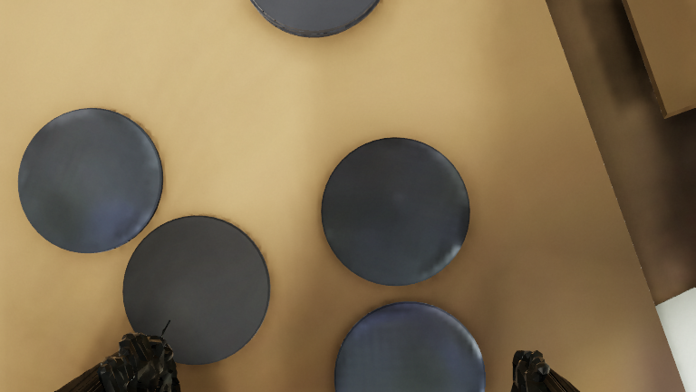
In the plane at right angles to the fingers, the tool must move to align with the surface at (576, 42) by 6.5 cm to the right and 2.3 cm up.
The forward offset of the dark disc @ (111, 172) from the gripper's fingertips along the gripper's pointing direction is 8.0 cm.
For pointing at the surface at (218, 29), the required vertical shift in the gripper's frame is up.
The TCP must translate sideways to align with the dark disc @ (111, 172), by 6.7 cm to the left.
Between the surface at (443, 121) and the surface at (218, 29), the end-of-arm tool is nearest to the surface at (443, 121).
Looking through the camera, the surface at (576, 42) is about 18.5 cm away.
